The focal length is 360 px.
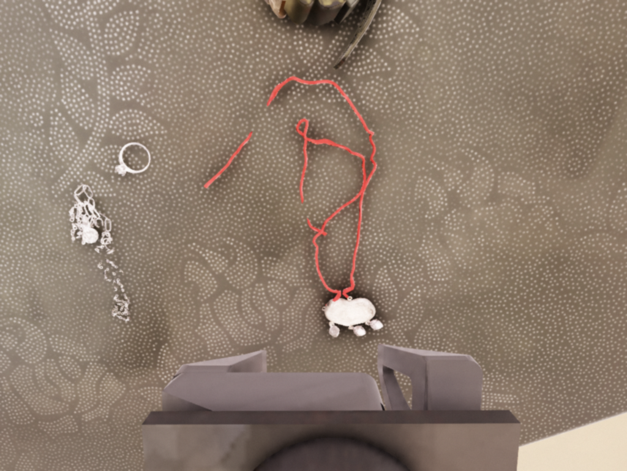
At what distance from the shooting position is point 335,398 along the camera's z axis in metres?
0.110

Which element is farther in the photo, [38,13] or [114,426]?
[114,426]

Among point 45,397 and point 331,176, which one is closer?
point 331,176

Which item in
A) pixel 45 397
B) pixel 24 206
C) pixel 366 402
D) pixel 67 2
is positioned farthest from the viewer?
pixel 45 397

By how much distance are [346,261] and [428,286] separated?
0.200 feet

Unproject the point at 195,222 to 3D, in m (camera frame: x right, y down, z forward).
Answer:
(-0.080, -0.009, 0.243)

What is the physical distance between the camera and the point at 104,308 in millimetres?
257

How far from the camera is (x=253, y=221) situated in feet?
0.796

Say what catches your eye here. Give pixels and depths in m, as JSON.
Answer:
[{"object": "pendant necklace", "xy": [341, 311], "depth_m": 0.248}, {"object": "ring", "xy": [122, 168], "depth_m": 0.231}]

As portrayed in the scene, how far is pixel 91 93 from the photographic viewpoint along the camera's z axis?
22.4cm

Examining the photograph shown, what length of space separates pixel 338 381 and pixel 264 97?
175 mm

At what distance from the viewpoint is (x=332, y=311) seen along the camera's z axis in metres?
0.248

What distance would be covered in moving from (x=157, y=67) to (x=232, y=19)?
0.180ft

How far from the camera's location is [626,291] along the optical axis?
0.834ft

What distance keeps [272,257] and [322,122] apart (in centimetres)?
9.5

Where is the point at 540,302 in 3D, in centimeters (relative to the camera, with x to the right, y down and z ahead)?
(16.2, 4.8, 25.6)

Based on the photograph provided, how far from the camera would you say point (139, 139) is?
0.757 ft

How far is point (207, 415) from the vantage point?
100 mm
